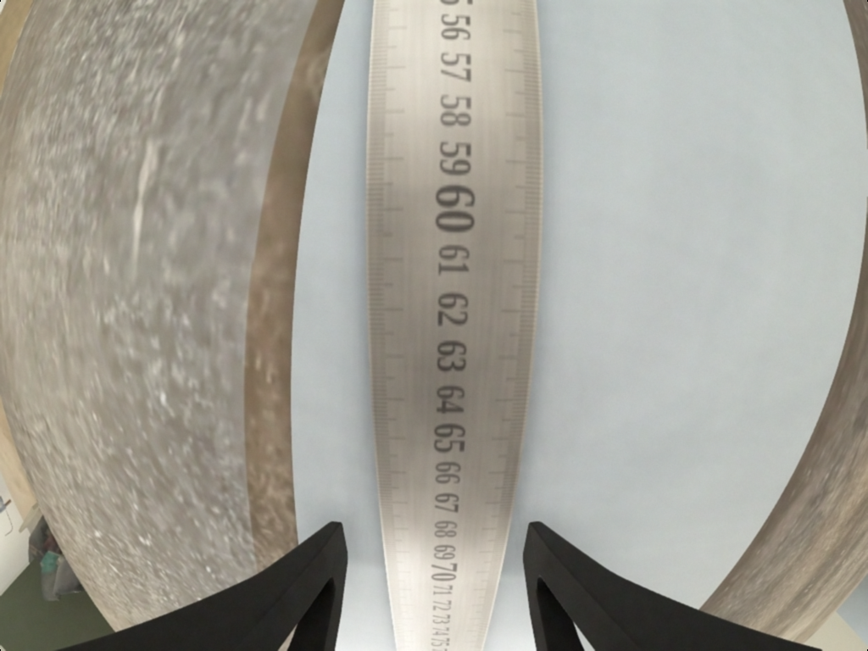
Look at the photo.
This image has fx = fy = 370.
<question>Gripper aimed at the spot at (x=367, y=322), within 24 millimetres?
1: Yes
2: No</question>
<answer>2</answer>
<question>Tell the distance of the fingers tips to the spot at (x=611, y=333).
1: 126 millimetres
2: 68 millimetres
3: 435 millimetres
4: 234 millimetres</question>
<answer>2</answer>
<question>Along the approach direction, how far must the gripper still advance to reach the spot at (x=367, y=322) in mm?</question>
<answer>5 millimetres</answer>
<question>Is the gripper to the left of the spot at (x=369, y=395) in the image?
1: Yes
2: No</question>
<answer>2</answer>
<question>Looking through the wrist camera, do I go up or down to face the spot at (x=369, y=395) head-on?
1: down
2: up</question>
<answer>2</answer>
